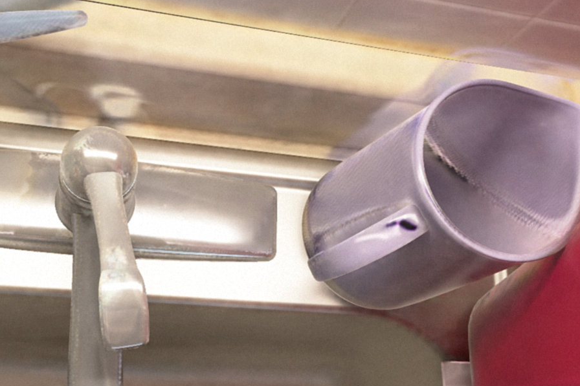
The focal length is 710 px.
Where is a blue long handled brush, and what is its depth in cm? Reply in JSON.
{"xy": [29, 26], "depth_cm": 34.3}
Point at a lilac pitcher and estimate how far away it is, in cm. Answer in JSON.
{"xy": [439, 235], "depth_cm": 36.1}
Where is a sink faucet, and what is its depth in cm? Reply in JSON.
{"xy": [124, 317], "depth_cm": 31.9}
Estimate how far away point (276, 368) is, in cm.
60.2
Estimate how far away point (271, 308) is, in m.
0.483
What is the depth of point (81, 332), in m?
0.359
